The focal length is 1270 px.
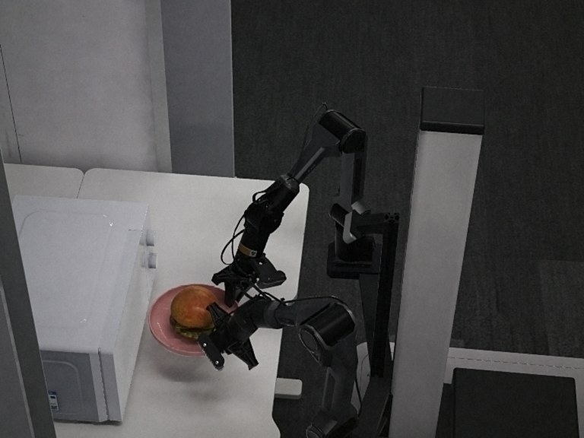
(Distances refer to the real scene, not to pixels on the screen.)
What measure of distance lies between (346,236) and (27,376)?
784 mm

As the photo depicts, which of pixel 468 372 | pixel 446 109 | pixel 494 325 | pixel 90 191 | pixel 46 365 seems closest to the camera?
pixel 446 109

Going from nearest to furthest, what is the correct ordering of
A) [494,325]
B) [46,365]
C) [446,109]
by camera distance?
1. [446,109]
2. [46,365]
3. [494,325]

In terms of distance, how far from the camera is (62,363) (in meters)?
2.632

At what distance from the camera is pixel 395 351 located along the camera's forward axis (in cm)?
279.0

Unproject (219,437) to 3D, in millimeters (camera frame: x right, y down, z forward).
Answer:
(-157, 474, 2760)

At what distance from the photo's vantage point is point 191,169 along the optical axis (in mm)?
4136

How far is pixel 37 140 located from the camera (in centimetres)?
332.7

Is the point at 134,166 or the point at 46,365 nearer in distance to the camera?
the point at 46,365

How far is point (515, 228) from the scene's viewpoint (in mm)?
4295

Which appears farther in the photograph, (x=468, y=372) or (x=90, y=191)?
(x=90, y=191)

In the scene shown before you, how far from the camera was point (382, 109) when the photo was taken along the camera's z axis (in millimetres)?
4733

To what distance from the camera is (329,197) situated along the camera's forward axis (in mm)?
4391

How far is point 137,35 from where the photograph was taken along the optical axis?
3.065m

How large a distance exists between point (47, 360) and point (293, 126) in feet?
7.153

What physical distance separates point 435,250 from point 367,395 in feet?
1.524

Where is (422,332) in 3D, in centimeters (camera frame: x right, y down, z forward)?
(27.9, 24.3, 272.6)

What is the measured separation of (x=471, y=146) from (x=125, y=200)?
1.211m

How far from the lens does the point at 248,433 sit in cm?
276.8

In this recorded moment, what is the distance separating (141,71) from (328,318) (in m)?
1.051

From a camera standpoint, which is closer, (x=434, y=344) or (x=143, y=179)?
(x=434, y=344)

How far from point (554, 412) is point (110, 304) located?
3.500ft

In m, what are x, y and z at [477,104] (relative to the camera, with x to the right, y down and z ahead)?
(0.344, -0.212, 2.355)
